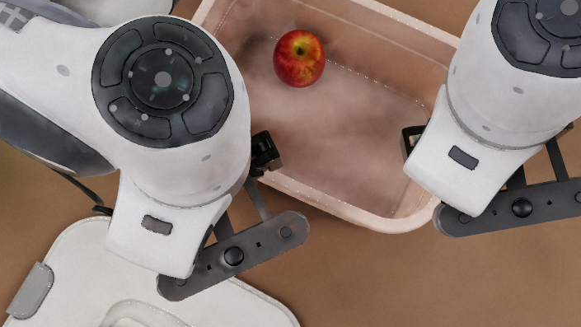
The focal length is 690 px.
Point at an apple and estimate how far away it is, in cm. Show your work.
Position in the image: (302, 48)
Edge pixels: (299, 29), (299, 88)
Apparent size = 88 − 29 = 59 px
Real size ≈ 7.3 cm
Depth = focal length × real size ÷ apparent size = 690 × 7.3 ÷ 59 = 85.4 cm
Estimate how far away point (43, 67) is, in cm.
36.2
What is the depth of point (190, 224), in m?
0.471
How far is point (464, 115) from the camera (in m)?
0.453
